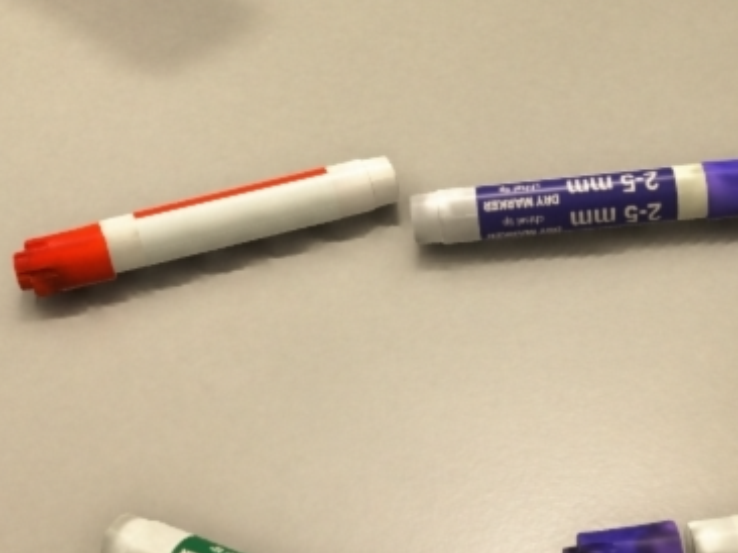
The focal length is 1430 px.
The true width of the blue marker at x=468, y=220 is 1.7 cm.
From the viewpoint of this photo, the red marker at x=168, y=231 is 44.9 cm away.
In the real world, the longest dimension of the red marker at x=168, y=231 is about 9.4 cm.
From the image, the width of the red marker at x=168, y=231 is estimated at 1.7 cm.
